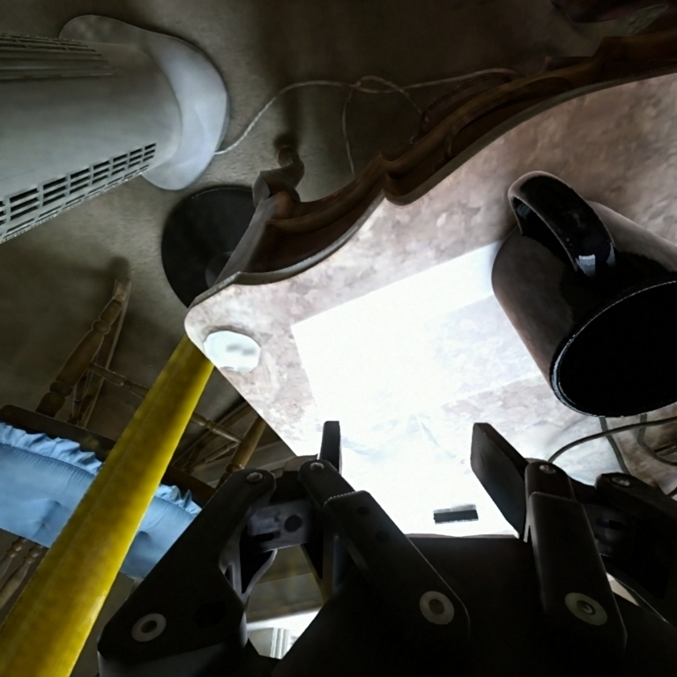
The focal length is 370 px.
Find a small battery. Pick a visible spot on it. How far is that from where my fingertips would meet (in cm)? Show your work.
Where the fingertips would meet: pixel (403, 439), depth ≈ 16.6 cm
Small battery: pixel (442, 517), depth ≈ 42.3 cm
Forward = object depth − fingertip depth = 42.3 − 16.6 = 25.7 cm
Right of the fingertips ≈ 8.9 cm
Down from the fingertips ≈ 15.9 cm
Total distance = √(forward² + right² + down²) = √(25.7² + 8.9² + 15.9²) = 31.5 cm
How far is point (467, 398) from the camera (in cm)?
32.0
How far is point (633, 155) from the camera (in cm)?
20.5
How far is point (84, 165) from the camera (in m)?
0.395
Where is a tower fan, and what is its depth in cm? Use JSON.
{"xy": [81, 129], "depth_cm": 38.5}
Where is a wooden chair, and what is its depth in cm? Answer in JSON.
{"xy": [77, 369], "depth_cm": 70.2}
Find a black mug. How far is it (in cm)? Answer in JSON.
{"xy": [548, 279], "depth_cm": 18.3}
